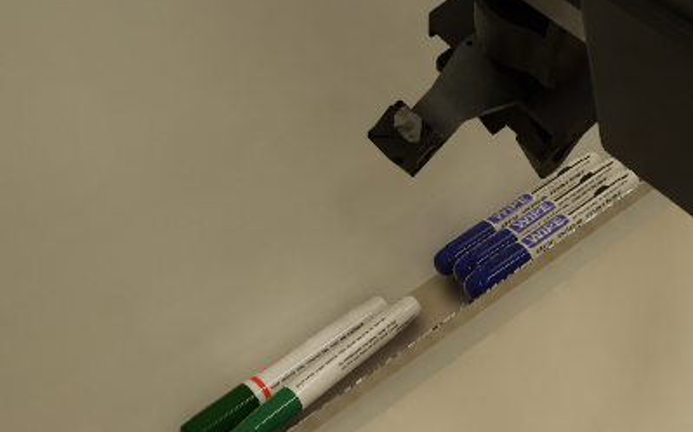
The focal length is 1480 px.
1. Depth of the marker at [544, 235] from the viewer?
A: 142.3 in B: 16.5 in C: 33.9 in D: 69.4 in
C
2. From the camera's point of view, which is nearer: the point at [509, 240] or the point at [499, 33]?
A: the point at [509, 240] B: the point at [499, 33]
B
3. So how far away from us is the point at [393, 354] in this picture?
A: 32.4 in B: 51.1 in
A
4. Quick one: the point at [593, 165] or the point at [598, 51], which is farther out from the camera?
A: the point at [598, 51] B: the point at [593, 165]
B
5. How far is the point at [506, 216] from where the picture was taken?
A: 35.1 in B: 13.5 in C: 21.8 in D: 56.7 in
A
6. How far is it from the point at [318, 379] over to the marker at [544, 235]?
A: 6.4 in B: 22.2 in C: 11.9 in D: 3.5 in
A
